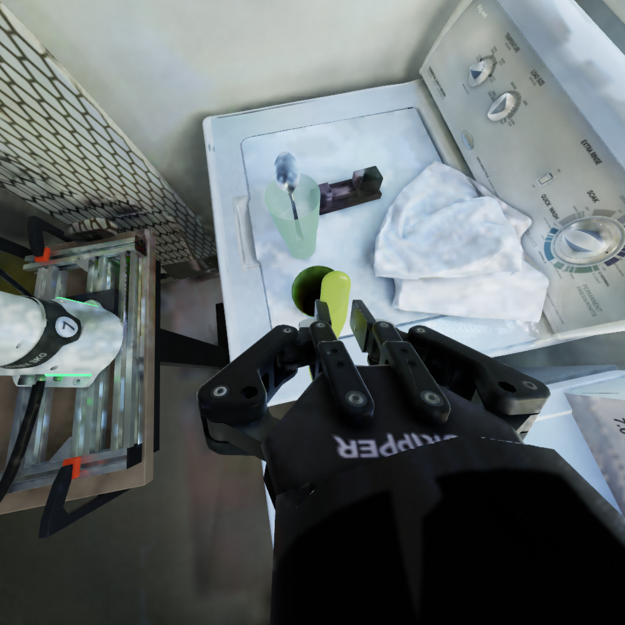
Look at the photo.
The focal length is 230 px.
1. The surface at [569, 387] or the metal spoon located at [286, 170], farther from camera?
surface at [569, 387]
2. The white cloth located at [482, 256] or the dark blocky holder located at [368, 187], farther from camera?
dark blocky holder
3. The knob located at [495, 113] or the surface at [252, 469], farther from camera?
surface at [252, 469]
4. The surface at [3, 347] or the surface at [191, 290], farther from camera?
surface at [191, 290]
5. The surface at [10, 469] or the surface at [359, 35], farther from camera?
surface at [359, 35]
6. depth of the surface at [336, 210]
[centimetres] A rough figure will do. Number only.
47
